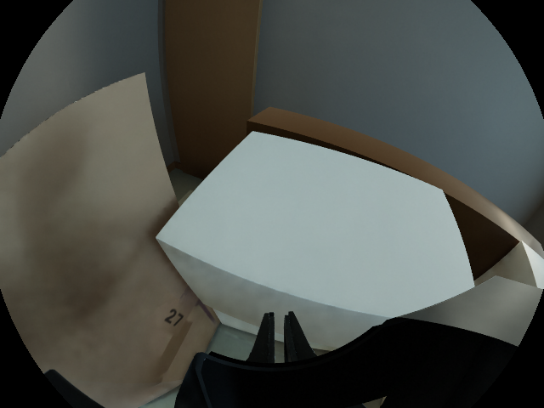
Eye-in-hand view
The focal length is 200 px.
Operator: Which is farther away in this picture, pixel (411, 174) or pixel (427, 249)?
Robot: Pixel (411, 174).
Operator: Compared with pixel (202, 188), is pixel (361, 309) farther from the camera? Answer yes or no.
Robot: No.
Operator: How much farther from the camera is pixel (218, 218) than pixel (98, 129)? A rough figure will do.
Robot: 8 cm.
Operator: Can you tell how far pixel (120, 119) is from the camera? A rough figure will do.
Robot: 10 cm.
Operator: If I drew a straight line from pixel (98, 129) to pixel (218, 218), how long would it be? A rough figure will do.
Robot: 12 cm.
